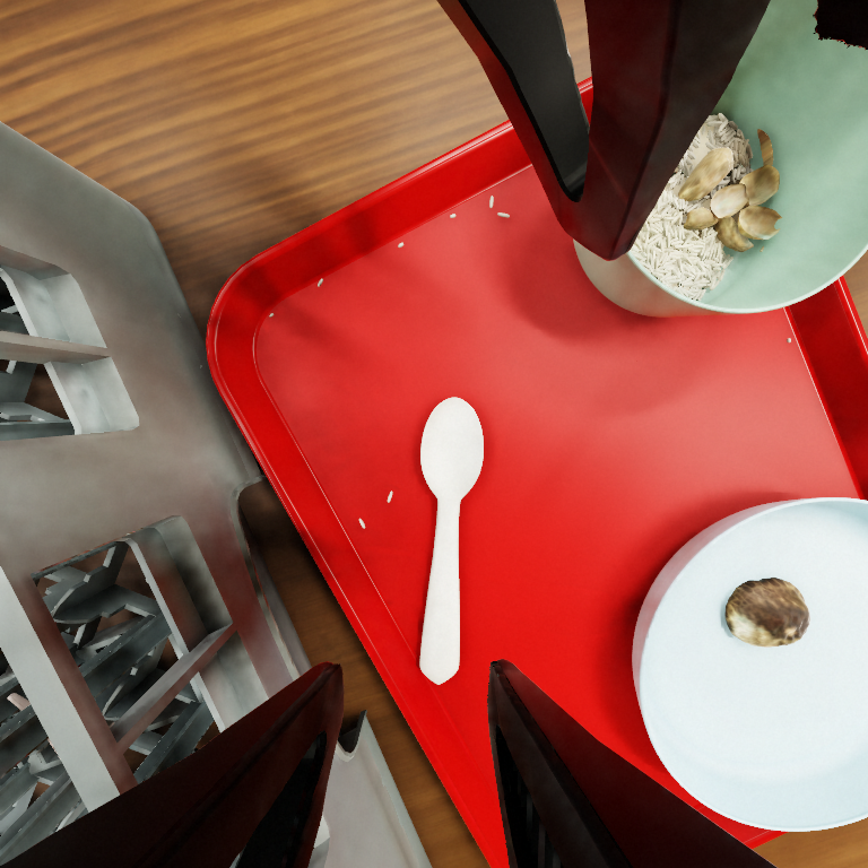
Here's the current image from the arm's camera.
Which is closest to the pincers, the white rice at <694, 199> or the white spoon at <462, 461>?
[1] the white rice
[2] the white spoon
2

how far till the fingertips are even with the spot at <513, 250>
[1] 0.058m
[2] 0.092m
2

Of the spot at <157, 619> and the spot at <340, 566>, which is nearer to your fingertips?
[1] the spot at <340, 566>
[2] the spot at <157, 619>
1

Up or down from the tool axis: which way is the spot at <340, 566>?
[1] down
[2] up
1

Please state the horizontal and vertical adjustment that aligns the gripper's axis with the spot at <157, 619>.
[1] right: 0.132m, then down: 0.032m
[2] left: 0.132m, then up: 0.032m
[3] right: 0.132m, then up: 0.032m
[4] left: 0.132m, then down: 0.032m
4

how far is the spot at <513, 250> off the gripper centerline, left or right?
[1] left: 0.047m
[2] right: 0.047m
2

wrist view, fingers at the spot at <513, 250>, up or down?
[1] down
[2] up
2

